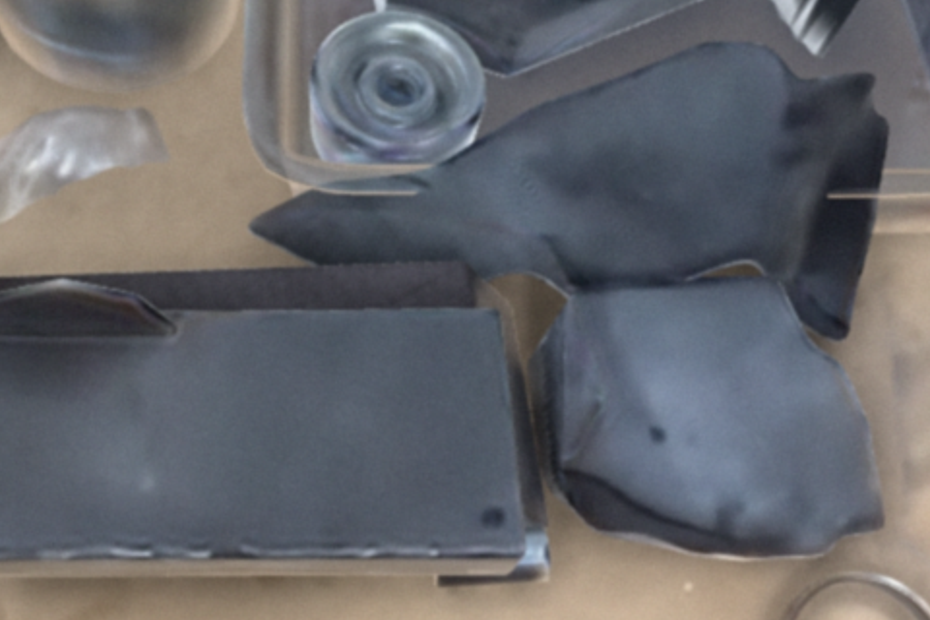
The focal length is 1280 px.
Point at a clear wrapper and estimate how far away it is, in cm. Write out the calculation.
Location: (70, 155)
Opposite edges: (38, 112), (65, 185)
Apparent size = √((65 - 38)² + (185 - 112)²) = 78 px
Real size ≈ 2.0 cm
Depth = focal length × real size / apparent size = 1280 × 2.0 / 78 = 32.8 cm
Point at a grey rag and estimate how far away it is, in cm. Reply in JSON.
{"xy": [729, 136], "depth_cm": 29.4}
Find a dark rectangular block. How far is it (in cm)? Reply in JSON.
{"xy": [194, 409], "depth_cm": 27.6}
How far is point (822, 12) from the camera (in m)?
0.385
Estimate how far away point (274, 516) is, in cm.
26.9
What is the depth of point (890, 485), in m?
0.348
